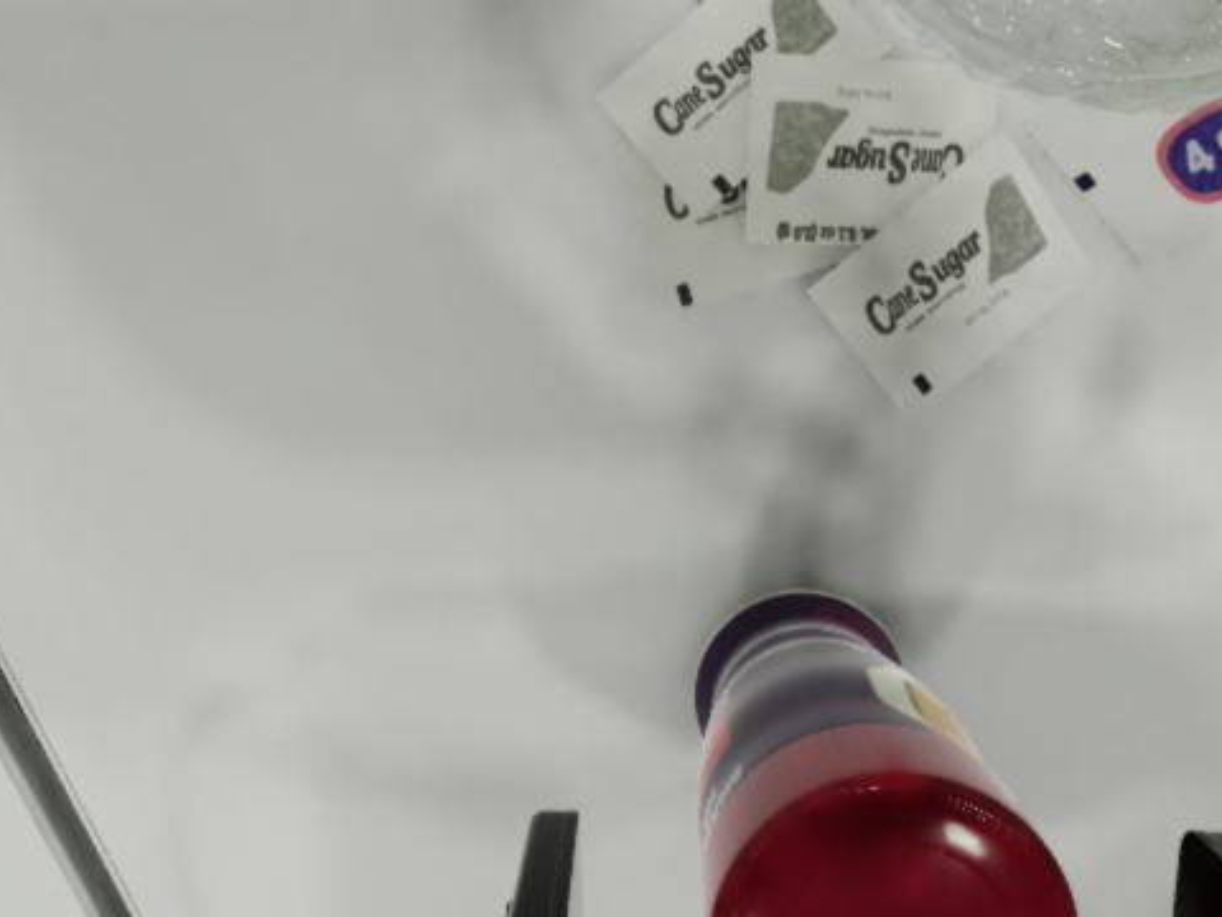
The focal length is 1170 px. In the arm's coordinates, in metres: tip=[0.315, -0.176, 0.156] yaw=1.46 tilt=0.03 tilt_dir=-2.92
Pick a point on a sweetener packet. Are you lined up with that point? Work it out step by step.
Sweetener packet: pixel (698, 98)
Spot straight below the gripper: (789, 651)
Error right in the image ≈ -0.025 m
Error up in the image ≈ 0.124 m
Image right, in the arm's axes = (cos(yaw), sin(yaw)) = (cos(1.46), sin(1.46)) = (0.111, 0.994)
Image up, in the arm's axes = (-sin(yaw), cos(yaw)) = (-0.994, 0.111)
Move = error right · image right + error up · image up = -0.025 · (0.111, 0.994) + 0.124 · (-0.994, 0.111) = (-0.126, -0.011) m
Target = tip + move = (0.315, -0.176) + (-0.126, -0.011) = (0.189, -0.187) m
Length of the move = √((-0.126)² + (-0.011)²) = 0.126 m
Lined up (within 0.02 m)? 0.126 ≥ 0.02, so no
